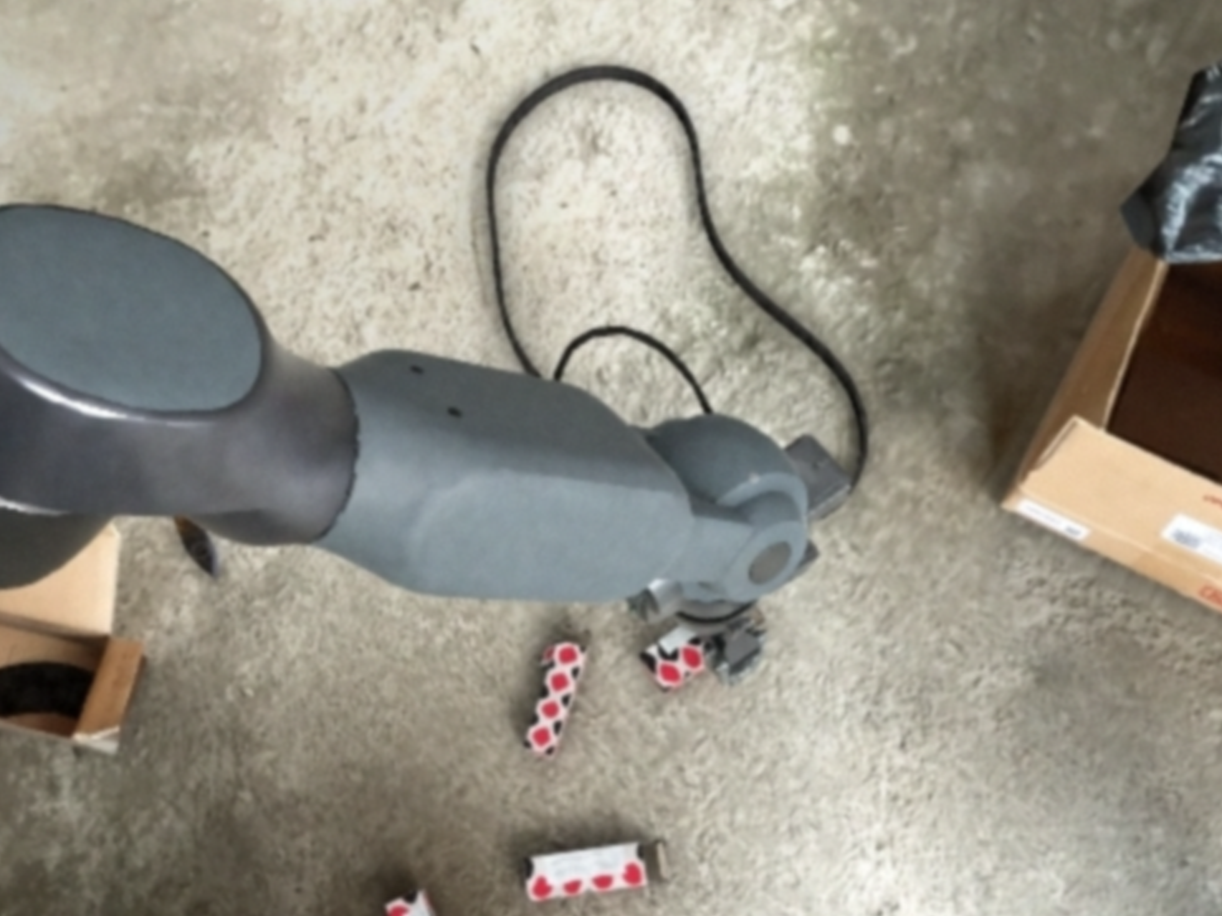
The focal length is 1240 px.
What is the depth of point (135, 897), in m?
0.937
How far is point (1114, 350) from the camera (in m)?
0.861
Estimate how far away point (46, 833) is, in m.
0.959
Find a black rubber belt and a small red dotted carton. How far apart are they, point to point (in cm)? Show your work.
Black rubber belt: pixel (623, 74), depth: about 114.3 cm
Small red dotted carton: pixel (567, 869), depth: about 89.6 cm
Offset across the image: about 65.9 cm
Depth offset = 114.3 - 89.6 = 24.7 cm
Distance = sqrt(offset across the image^2 + depth offset^2) = sqrt(65.9^2 + 24.7^2) = 70.4 cm
